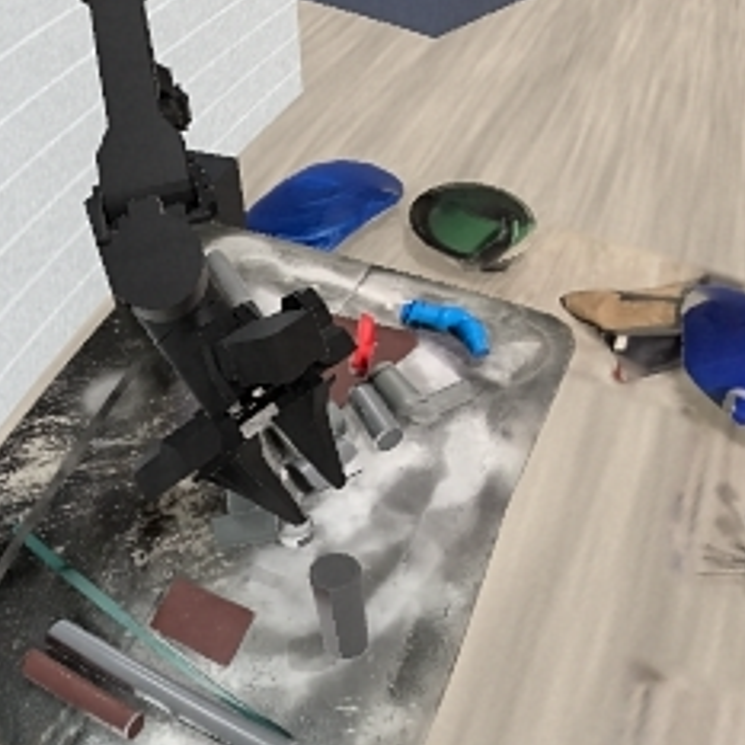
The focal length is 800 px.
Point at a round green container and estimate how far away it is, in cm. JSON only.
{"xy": [500, 235], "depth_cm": 113.4}
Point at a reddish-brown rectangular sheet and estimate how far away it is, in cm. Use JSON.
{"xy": [187, 618], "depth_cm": 57.8}
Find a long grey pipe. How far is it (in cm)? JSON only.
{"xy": [222, 730], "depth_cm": 50.9}
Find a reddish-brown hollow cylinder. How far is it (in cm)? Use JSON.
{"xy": [87, 695], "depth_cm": 52.2}
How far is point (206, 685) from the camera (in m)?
0.550
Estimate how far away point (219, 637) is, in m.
0.570
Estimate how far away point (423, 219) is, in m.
1.192
